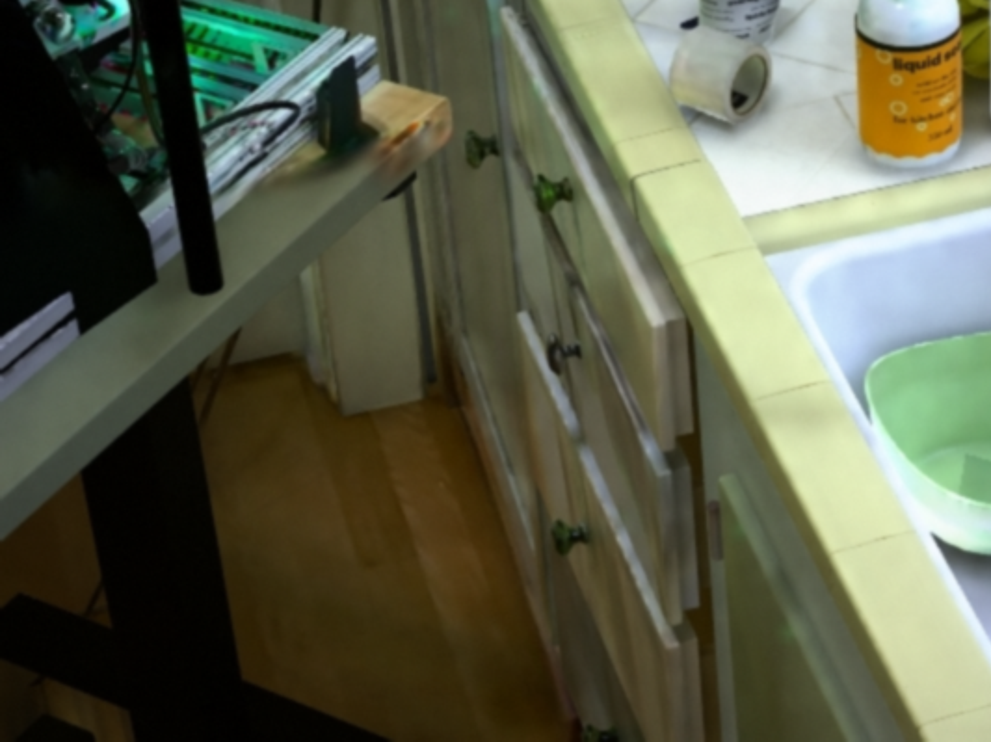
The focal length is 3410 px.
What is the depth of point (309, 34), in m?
2.484
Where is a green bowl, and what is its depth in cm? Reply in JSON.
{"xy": [990, 478], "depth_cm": 230.9}
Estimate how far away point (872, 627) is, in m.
1.928
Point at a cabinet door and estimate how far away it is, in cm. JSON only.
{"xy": [759, 599], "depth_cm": 224.4}
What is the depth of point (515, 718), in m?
3.225
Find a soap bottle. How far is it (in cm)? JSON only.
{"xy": [897, 54], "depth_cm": 223.6}
